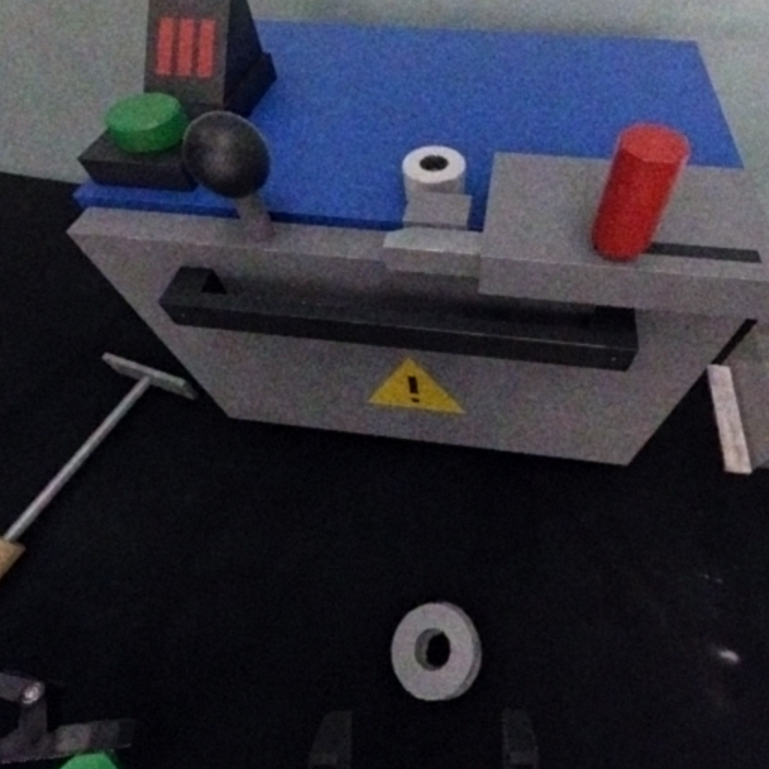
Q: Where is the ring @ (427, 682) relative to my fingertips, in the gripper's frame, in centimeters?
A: 0.3 centimetres left, 1.2 centimetres down and 5.7 centimetres forward.
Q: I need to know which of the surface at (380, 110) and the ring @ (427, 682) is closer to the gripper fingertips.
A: The ring @ (427, 682).
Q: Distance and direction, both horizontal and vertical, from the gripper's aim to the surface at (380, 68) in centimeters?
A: 2.4 centimetres left and 25.7 centimetres up.
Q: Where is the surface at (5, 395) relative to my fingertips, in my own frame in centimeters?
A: 28.9 centimetres left, 11.3 centimetres up and 15.6 centimetres forward.
